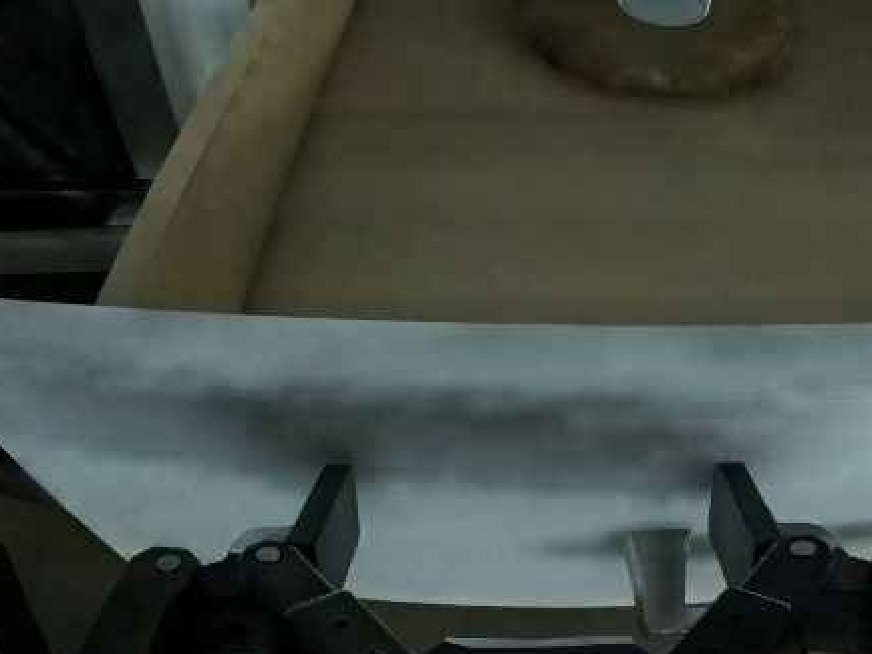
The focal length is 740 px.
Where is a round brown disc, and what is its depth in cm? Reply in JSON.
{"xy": [730, 51], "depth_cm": 40.4}
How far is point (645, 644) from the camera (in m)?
0.852
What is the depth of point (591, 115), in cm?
38.3
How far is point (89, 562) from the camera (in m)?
0.893
